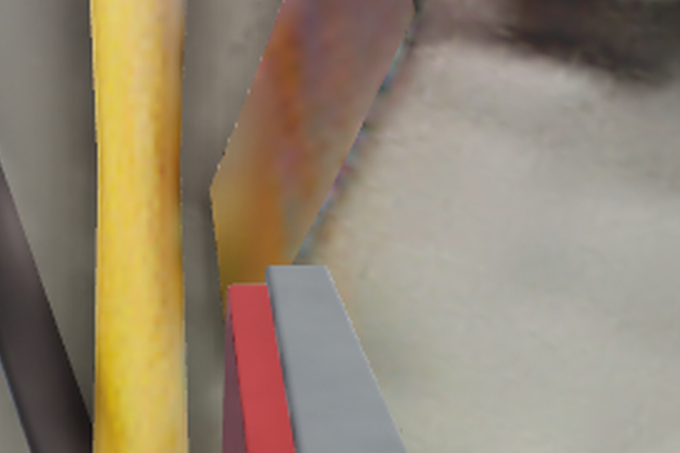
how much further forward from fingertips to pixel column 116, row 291 about 2.4 cm
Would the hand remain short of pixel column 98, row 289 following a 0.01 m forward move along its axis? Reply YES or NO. YES
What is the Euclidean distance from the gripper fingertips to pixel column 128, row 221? about 2.7 cm
